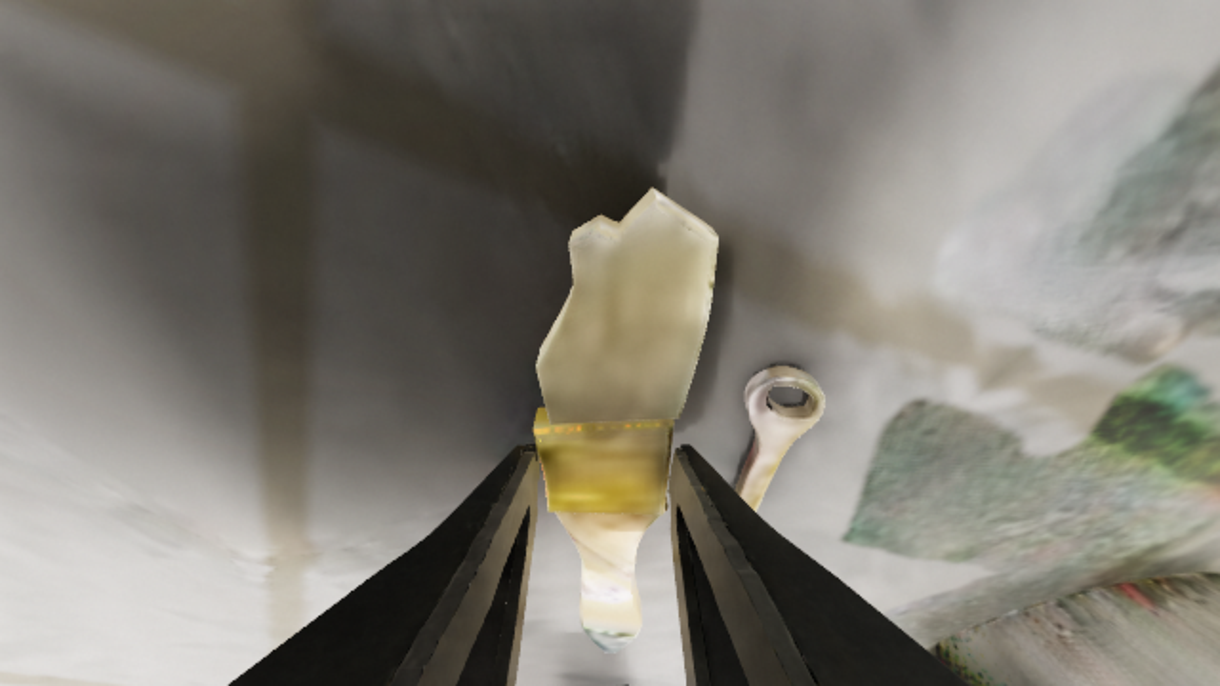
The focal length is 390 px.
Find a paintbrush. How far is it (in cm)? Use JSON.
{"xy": [609, 399], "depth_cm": 8.3}
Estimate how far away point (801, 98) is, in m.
0.091
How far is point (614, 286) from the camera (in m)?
0.068
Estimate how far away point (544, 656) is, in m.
0.240
